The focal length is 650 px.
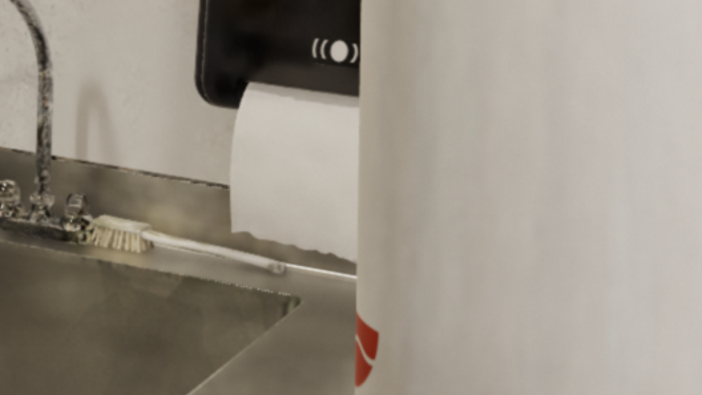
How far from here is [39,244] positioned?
34.11 inches

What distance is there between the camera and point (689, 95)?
106mm

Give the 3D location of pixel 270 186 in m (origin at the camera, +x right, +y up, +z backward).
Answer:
(-0.080, 0.009, -0.680)

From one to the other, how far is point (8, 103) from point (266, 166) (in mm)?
505

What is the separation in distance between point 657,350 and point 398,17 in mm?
78

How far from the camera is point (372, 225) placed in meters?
0.136

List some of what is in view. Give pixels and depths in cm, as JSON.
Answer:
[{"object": "white dish brush", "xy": [142, 234], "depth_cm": 88.7}, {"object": "faucet", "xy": [41, 209], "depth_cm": 90.6}]

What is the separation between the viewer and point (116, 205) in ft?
3.111

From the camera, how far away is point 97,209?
37.64 inches

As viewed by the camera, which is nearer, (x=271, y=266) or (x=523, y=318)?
(x=523, y=318)

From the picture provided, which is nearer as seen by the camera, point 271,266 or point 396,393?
point 396,393

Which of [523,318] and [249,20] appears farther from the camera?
[249,20]

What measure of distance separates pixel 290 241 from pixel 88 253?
303 mm

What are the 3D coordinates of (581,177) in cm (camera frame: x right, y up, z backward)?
(3.9, 0.3, -10.7)

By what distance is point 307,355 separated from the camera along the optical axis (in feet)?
1.938

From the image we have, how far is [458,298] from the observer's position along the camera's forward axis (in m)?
0.117

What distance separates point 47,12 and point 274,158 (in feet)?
1.573

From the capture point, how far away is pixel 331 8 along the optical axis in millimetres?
648
